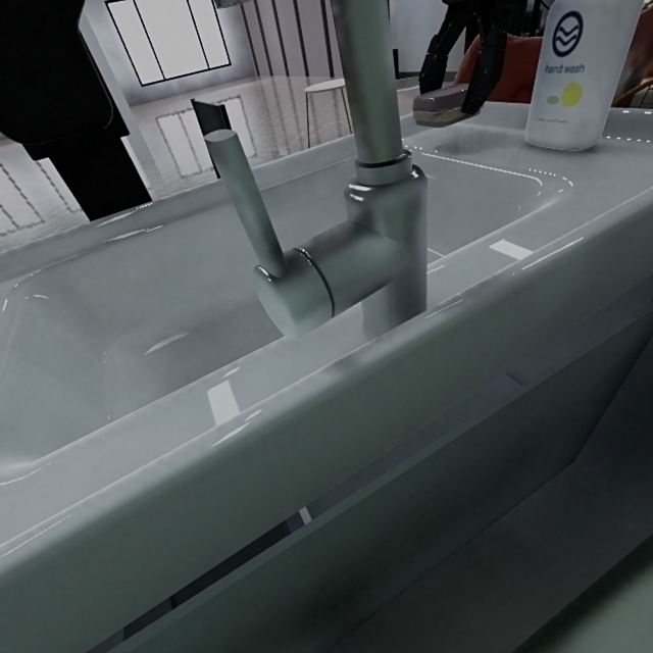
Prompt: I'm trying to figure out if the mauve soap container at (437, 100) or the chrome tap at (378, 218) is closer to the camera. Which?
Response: the chrome tap

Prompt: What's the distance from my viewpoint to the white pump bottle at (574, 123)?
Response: 0.416 m

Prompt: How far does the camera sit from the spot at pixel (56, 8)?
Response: 0.491 m

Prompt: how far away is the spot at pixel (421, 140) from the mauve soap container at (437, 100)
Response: 0.112 m

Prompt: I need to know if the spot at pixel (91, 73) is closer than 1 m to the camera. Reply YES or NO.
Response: YES

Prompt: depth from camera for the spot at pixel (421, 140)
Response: 0.589 m

